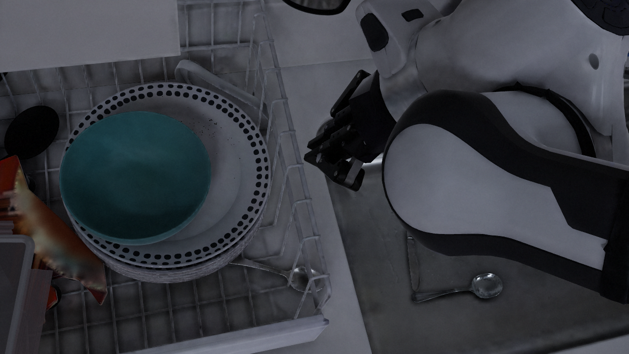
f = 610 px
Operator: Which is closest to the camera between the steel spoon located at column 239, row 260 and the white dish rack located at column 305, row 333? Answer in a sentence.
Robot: Depth-wise, of the steel spoon located at column 239, row 260 and the white dish rack located at column 305, row 333, the nearer is the white dish rack.
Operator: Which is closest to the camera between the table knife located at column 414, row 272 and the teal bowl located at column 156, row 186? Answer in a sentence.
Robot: Depth-wise, of the table knife located at column 414, row 272 and the teal bowl located at column 156, row 186, the nearer is the teal bowl.
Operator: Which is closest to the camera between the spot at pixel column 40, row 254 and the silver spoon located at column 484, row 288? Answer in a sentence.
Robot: Depth-wise, of the spot at pixel column 40, row 254 and the silver spoon located at column 484, row 288, the nearer is the spot at pixel column 40, row 254.
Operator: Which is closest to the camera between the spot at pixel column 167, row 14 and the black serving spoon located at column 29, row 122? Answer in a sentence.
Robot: Depth-wise, of the spot at pixel column 167, row 14 and the black serving spoon located at column 29, row 122, the nearer is the spot at pixel column 167, row 14.
